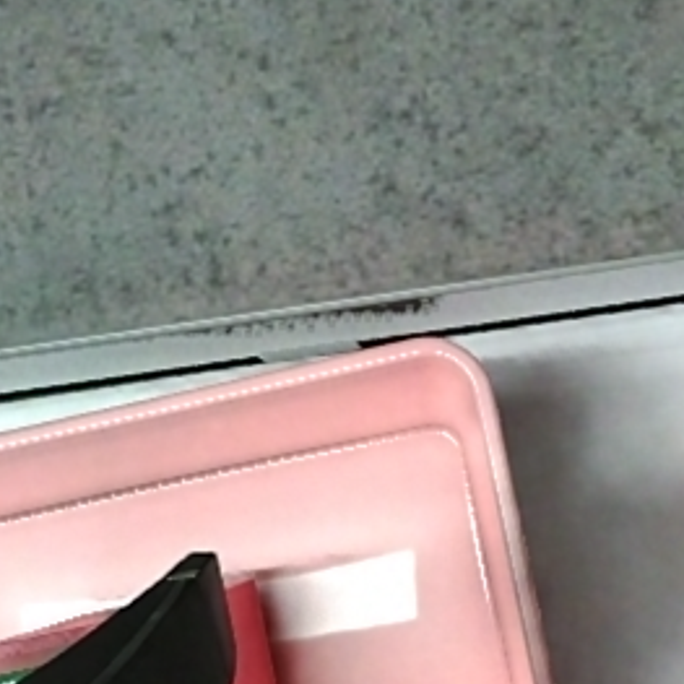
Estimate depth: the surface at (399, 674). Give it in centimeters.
27 centimeters
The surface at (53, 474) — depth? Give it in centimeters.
24 centimeters
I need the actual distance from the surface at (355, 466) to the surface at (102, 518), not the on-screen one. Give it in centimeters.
9 centimeters
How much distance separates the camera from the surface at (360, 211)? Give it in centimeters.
20 centimeters
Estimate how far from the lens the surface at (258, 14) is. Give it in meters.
0.22 meters
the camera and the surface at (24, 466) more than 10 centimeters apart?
yes
